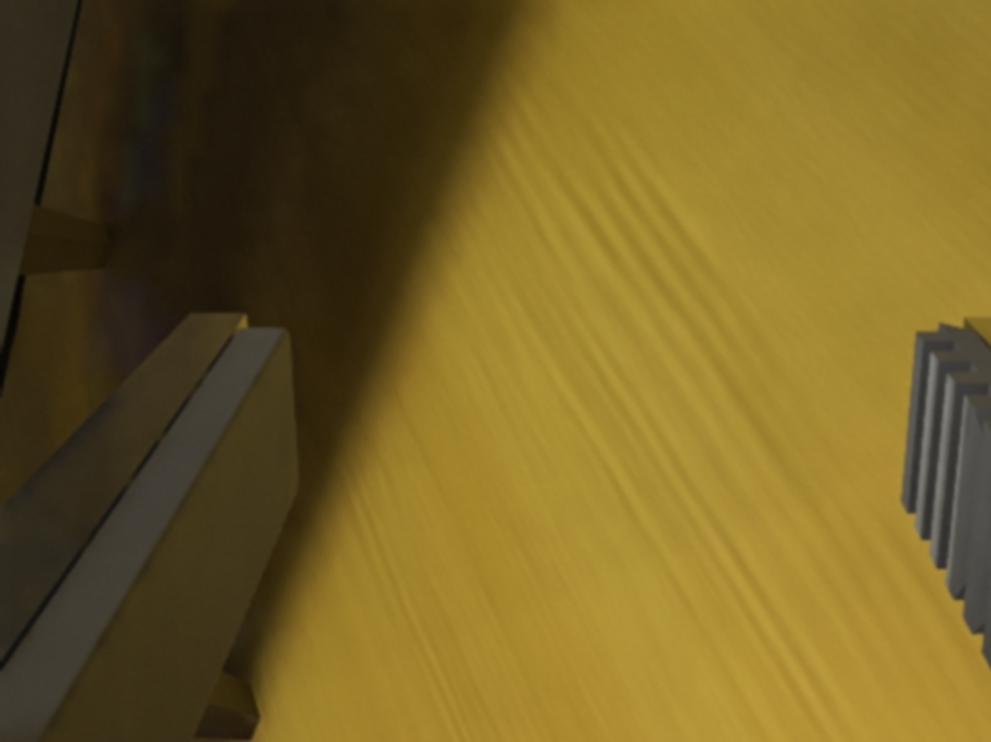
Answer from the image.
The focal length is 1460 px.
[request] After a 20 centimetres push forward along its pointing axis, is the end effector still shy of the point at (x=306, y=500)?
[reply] yes
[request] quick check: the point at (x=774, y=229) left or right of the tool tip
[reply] right
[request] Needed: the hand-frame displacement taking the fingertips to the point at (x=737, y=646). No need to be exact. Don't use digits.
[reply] right three centimetres, down eleven centimetres, forward fifteen centimetres
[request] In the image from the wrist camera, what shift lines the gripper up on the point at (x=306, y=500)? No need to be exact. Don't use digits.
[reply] left eight centimetres, down fifteen centimetres
